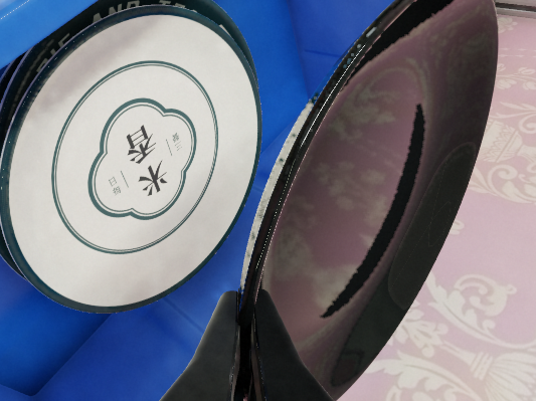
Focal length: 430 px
- lateral move to align with the white plate at (x=112, y=195): 7.8 centimeters left.
